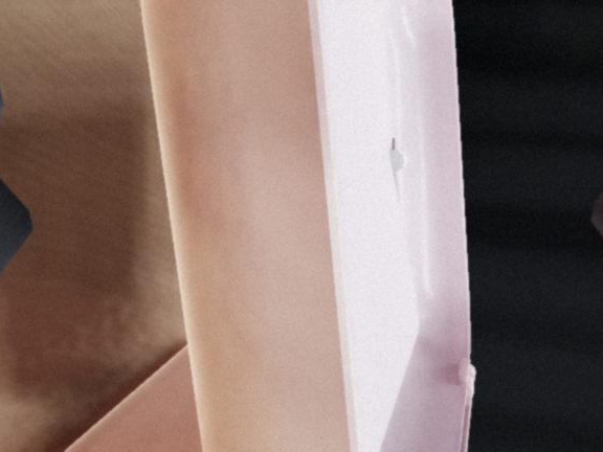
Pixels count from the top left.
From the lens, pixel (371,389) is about 18.1 centimetres away.
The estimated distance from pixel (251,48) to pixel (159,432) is 18.2 centimetres.
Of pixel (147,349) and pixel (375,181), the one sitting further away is pixel (147,349).
